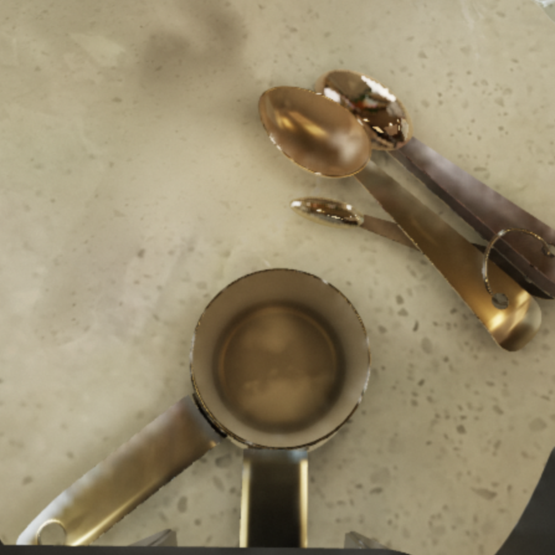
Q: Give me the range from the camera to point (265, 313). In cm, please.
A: approx. 20.5 centimeters
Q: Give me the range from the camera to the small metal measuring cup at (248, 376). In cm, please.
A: approx. 20.0 centimeters
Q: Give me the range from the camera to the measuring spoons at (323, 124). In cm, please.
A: approx. 24.0 centimeters
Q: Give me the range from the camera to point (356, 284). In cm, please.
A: approx. 22.0 centimeters
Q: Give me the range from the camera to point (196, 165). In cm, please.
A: approx. 24.0 centimeters
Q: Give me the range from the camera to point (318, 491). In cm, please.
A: approx. 19.2 centimeters
